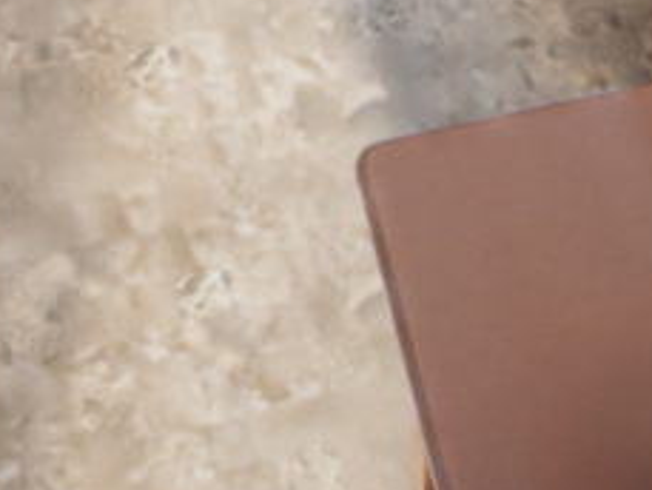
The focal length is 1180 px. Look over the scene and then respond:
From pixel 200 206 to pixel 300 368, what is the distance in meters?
0.21

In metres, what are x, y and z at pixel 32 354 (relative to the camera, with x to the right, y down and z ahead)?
(-0.266, 0.101, 1.121)

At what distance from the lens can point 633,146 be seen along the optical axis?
0.61m

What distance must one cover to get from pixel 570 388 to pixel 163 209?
0.71 m

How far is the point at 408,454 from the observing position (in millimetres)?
1038

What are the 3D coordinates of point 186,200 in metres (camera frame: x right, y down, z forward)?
(-0.135, -0.043, 1.195)

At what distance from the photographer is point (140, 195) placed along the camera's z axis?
120.2 centimetres

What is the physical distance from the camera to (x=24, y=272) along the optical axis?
1167 millimetres

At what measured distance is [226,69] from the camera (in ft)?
4.19

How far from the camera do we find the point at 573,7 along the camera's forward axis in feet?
4.22

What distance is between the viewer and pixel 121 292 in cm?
114.7

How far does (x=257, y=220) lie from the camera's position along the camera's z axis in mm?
1176

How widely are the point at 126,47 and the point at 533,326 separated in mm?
838

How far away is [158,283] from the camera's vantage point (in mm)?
1149

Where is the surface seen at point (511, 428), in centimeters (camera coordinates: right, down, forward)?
(8.6, 8.5, 54.0)
